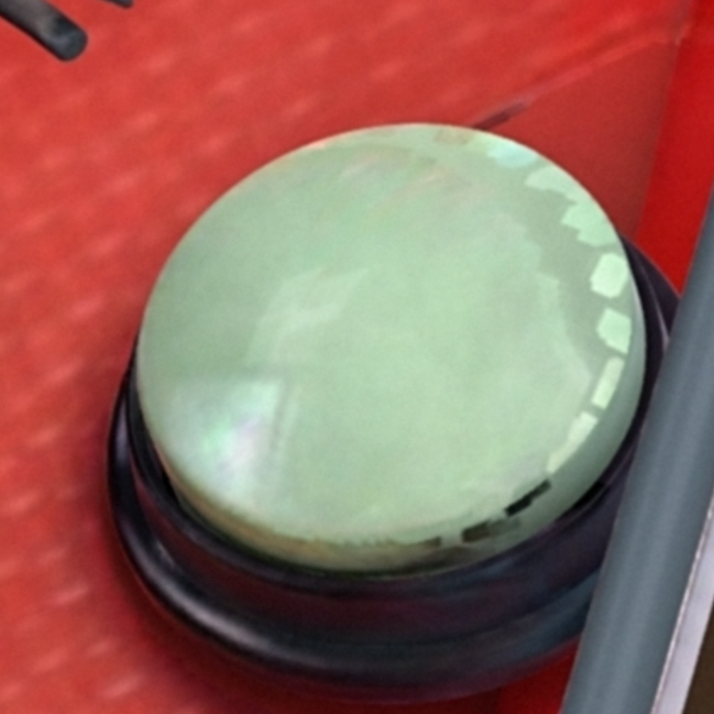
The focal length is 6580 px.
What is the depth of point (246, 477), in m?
0.929
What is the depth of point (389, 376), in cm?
92.6
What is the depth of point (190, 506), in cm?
94.2
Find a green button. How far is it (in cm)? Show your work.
Pixel: (351, 537)
Opposite edges: (297, 693), (462, 126)
Apparent span = √((462 - 297)² + (693 - 126)²) = 591 px
Actual span ≈ 8.6 cm
Depth = focal length × actual span / apparent span = 6580 × 8.6 / 591 = 95.7 cm
